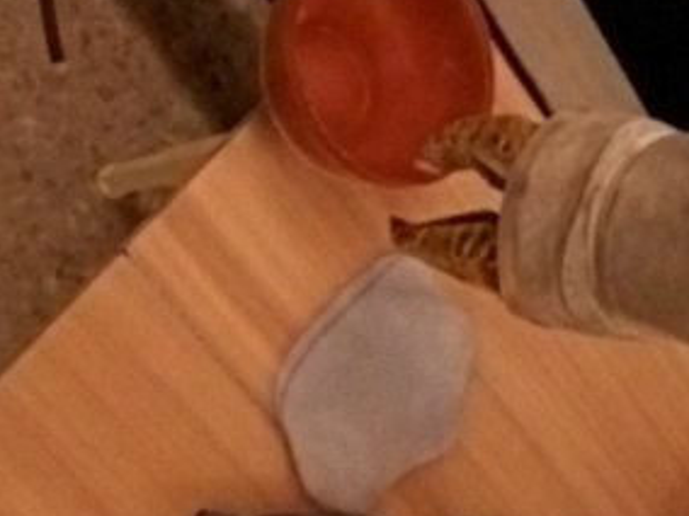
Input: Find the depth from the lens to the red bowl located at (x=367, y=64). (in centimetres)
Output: 73.0 cm
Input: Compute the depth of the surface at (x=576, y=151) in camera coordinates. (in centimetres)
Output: 47.8 cm
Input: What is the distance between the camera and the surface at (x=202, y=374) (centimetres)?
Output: 65.9 cm
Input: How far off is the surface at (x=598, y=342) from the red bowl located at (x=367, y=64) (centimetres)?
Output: 26.9 cm
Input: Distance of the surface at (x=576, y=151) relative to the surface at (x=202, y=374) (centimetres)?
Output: 26.9 cm
